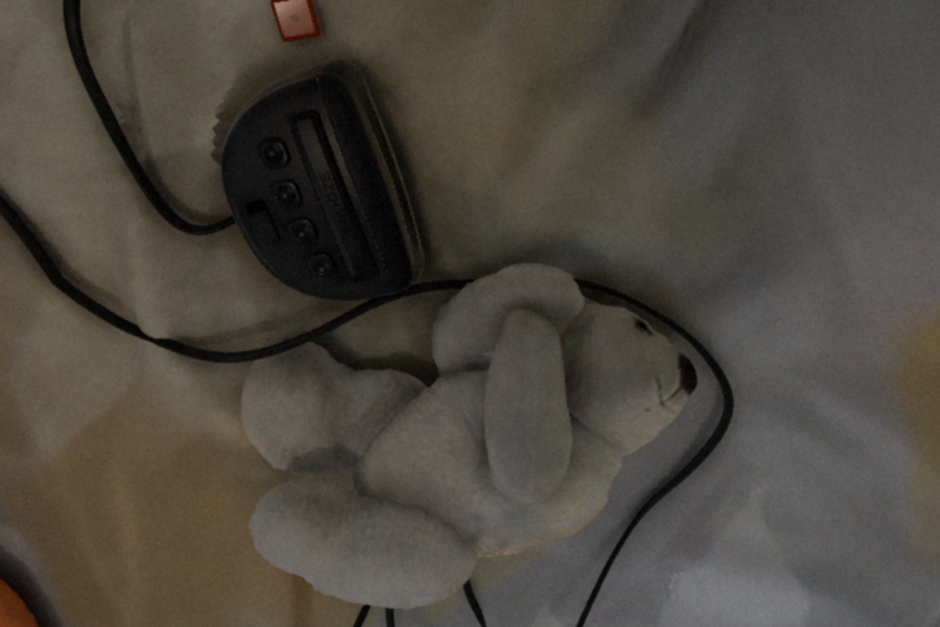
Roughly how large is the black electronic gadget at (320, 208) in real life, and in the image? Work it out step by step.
Real span ≈ 9.1 cm
Opposite edges: (277, 79), (351, 300)
Apparent span = √((351 − 277)² + (300 − 79)²) = 233 px
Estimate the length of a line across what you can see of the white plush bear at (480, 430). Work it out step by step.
Real span ≈ 17.6 cm
Opposite edges: (251, 516), (684, 355)
Apparent span = √((684 − 251)² + (516 − 355)²) = 462 px
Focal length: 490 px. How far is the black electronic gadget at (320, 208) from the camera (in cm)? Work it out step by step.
Distance = focal length × real span / apparent span = 490 × 9.1 / 233 = 19.1 cm
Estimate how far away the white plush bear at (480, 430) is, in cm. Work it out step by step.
Distance = focal length × real span / apparent span = 490 × 17.6 / 462 = 18.7 cm
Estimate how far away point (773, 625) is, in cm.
30.9
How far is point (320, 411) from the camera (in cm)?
21.2
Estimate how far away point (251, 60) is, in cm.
19.7
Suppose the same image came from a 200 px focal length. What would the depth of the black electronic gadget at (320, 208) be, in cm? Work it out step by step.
Distance = focal length × real span / apparent span = 200 × 9.1 / 233 = 7.8 cm
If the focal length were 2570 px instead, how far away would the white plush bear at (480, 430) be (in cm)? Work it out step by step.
Distance = focal length × real span / apparent span = 2570 × 17.6 / 462 = 97.9 cm
